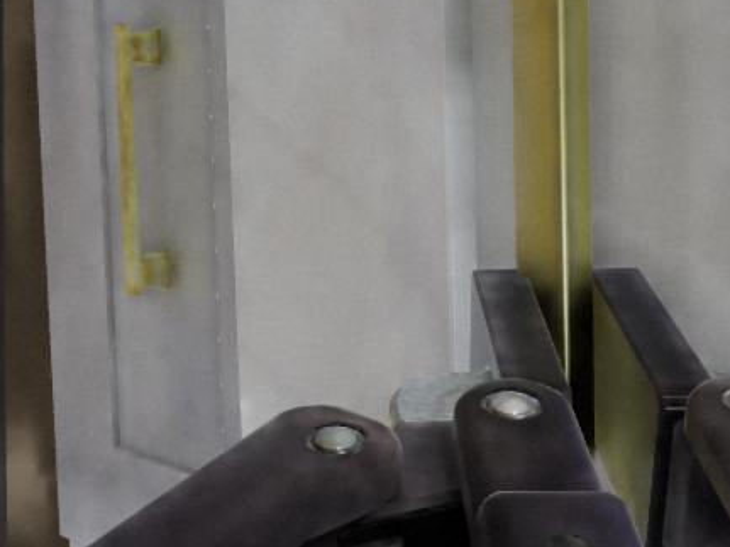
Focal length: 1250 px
- Tell me the distance from the viewpoint to the spot at (x=175, y=449).
[a] 326.4 centimetres
[b] 74.3 centimetres
[c] 155.7 centimetres
[d] 35.5 centimetres
- b
- In terms of depth, which comes first from the camera: the spot at (x=458, y=363) or the spot at (x=232, y=436)?
[a] the spot at (x=232, y=436)
[b] the spot at (x=458, y=363)
- b
- Is the spot at (x=210, y=7) at less than 160 centimetres from the camera?
[a] Yes
[b] No
- a
- Tell me the distance from the camera to the spot at (x=229, y=229).
[a] 31.7 centimetres
[b] 67.5 centimetres
- b
- What's the camera-distance offset of the spot at (x=48, y=373) beyond the spot at (x=178, y=354)?
[a] 13.3 centimetres
[b] 25.4 centimetres
- b
